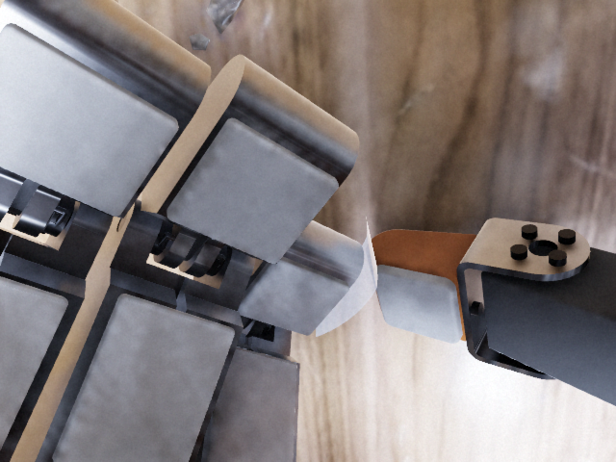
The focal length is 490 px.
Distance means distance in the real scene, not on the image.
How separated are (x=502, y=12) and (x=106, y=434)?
145mm

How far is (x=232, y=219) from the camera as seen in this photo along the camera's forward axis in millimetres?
96

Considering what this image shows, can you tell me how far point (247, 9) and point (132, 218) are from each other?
90mm

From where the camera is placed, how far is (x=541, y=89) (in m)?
0.144

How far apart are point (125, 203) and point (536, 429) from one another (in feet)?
0.556

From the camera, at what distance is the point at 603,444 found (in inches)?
6.91

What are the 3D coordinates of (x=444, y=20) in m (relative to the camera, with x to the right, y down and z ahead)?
(0.040, -0.062, 0.144)

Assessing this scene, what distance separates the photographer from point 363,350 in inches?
7.43

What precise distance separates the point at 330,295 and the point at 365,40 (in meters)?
0.079

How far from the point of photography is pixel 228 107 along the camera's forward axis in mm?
85

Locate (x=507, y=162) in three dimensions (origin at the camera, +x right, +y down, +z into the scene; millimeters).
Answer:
(62, -21, 153)

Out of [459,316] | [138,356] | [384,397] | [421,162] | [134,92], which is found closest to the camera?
[134,92]

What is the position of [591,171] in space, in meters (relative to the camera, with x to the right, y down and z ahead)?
(0.085, -0.018, 0.147)

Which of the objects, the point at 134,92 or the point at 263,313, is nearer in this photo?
the point at 134,92

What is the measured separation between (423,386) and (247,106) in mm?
140

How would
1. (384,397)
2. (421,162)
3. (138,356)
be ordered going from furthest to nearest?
(384,397)
(421,162)
(138,356)

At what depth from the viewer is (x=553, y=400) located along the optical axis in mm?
175

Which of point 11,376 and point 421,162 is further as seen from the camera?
point 421,162

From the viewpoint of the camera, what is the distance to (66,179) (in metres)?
0.077

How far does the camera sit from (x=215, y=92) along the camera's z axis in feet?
0.307

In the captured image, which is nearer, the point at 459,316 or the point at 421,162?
the point at 459,316

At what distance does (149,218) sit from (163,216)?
0.037ft

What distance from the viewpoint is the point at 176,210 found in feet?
0.299
